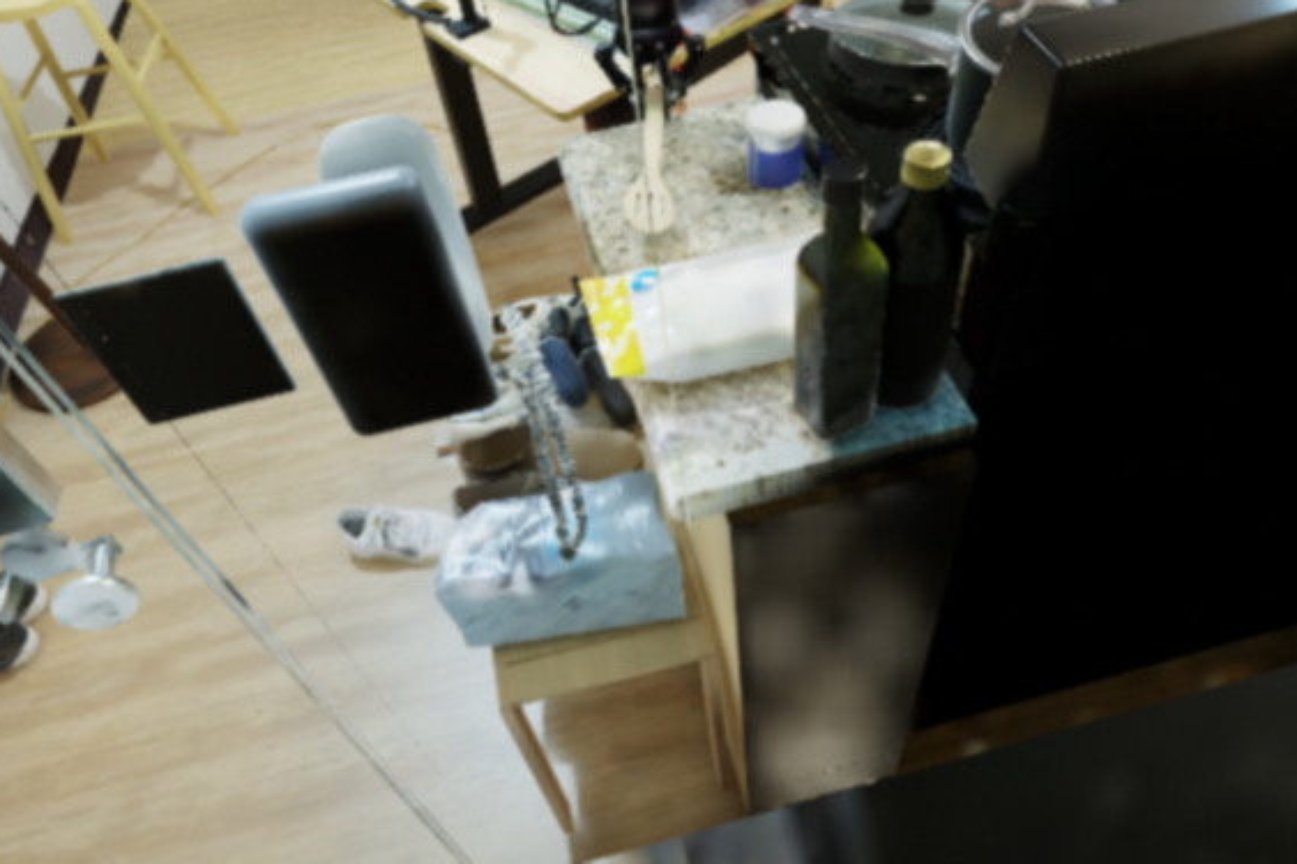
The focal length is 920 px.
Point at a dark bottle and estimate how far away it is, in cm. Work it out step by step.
Pixel: (835, 300)
Endpoints: (794, 320), (884, 322)
Apparent size = √((884 − 794)² + (322 − 320)²) = 90 px
True size ≈ 7.1 cm
Depth = focal length × true size / apparent size = 920 × 7.1 / 90 = 72.6 cm
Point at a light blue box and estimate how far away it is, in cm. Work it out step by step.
Pixel: (517, 597)
Endpoints: (435, 579), (674, 541)
Apparent size = √((674 − 435)² + (579 − 541)²) = 242 px
True size ≈ 27.9 cm
Depth = focal length × true size / apparent size = 920 × 27.9 / 242 = 106.1 cm
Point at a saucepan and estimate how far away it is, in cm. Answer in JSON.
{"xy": [975, 74], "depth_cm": 90.0}
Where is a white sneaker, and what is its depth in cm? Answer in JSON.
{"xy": [395, 535], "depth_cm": 176.2}
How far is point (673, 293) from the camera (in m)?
0.905
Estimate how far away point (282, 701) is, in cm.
163.2
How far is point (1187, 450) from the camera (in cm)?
100.4
